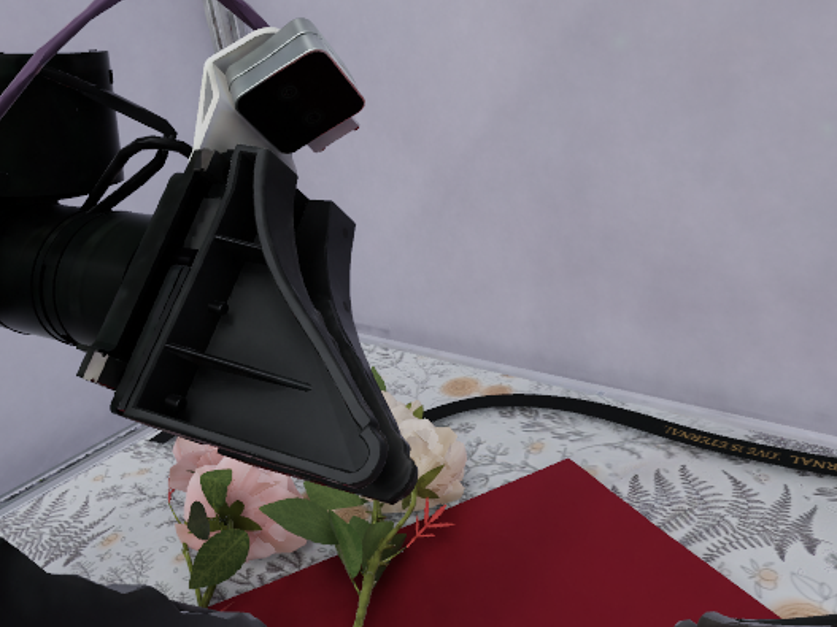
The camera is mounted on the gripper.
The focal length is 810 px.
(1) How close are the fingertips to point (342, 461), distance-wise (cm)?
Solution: 15.9 centimetres.
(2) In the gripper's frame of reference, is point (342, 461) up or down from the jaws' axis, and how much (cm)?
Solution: 6.8 centimetres down.
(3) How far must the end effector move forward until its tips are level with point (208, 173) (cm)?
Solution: About 20.7 centimetres.
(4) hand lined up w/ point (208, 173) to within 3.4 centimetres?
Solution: no
